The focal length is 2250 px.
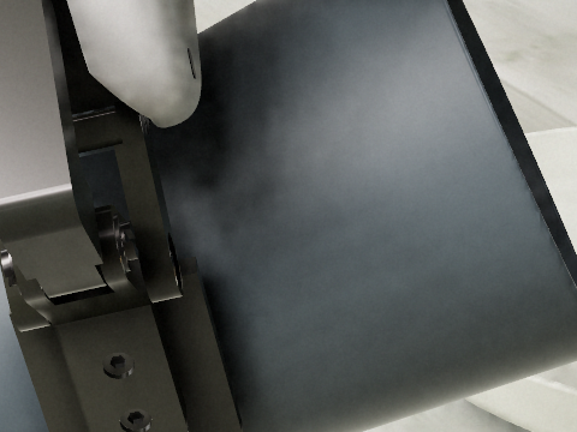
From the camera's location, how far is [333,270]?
38.2 centimetres

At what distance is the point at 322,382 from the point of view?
0.394 metres

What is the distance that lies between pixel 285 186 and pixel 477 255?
35 mm

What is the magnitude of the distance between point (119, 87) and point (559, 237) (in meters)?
0.134

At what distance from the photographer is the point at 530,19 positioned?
40.62 inches

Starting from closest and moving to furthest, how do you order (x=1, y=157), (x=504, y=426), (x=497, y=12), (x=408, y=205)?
(x=1, y=157)
(x=408, y=205)
(x=504, y=426)
(x=497, y=12)

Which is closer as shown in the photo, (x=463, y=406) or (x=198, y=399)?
(x=198, y=399)

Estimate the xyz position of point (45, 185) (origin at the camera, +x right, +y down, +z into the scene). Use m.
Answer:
(-0.035, -0.004, 0.320)

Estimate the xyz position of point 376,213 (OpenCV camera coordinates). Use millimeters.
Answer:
(15, -1, 379)

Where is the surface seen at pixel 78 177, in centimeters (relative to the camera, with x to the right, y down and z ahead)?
(-3.1, -0.6, 32.9)

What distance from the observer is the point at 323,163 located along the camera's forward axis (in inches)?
14.98

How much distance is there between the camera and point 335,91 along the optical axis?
1.254ft

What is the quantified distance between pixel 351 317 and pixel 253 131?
0.036 meters

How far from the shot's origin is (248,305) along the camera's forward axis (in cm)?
38.6

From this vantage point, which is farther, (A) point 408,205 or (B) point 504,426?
(B) point 504,426

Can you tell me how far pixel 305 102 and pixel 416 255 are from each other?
32 millimetres

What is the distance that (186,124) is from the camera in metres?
0.392

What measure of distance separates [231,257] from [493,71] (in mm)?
96

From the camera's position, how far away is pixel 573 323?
0.391 metres

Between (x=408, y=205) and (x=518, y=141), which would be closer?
(x=408, y=205)

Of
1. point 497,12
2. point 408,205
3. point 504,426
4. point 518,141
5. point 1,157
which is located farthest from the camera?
point 497,12

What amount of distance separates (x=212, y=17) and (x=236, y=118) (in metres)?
0.642

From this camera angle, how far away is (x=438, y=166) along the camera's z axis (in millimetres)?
376
